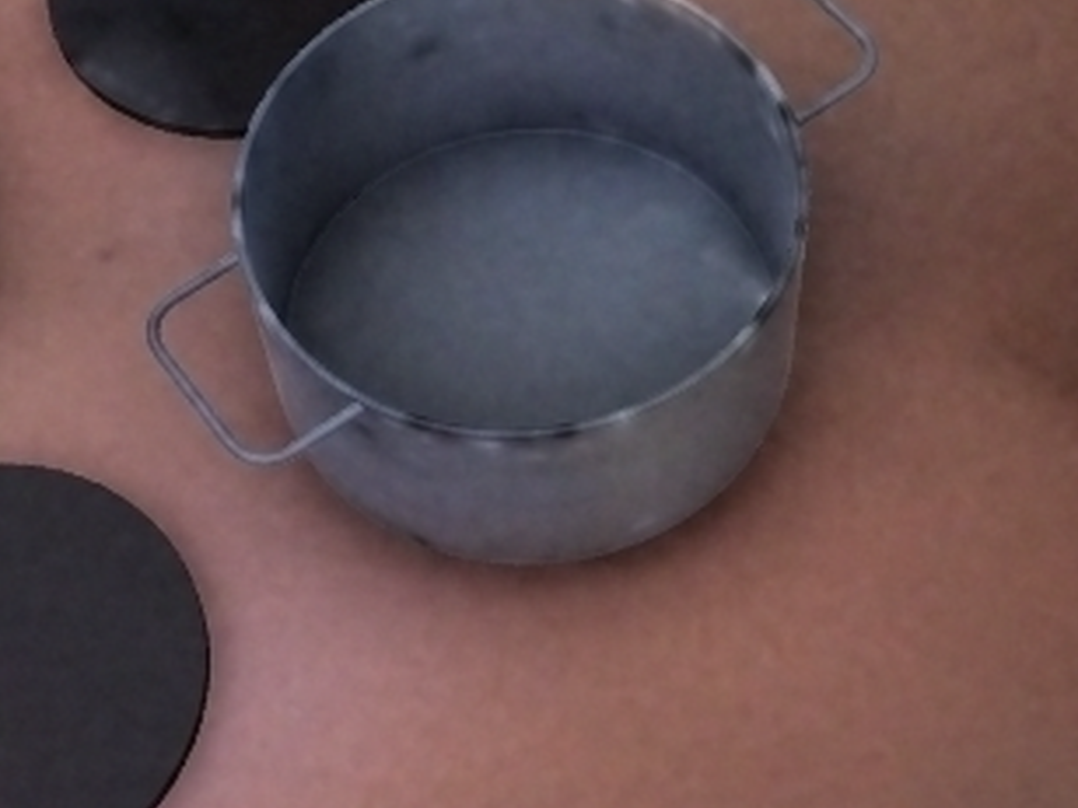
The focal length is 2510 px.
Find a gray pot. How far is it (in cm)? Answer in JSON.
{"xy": [414, 253], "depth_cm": 56.7}
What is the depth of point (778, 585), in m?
0.521
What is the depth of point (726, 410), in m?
0.496
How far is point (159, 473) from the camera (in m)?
0.553
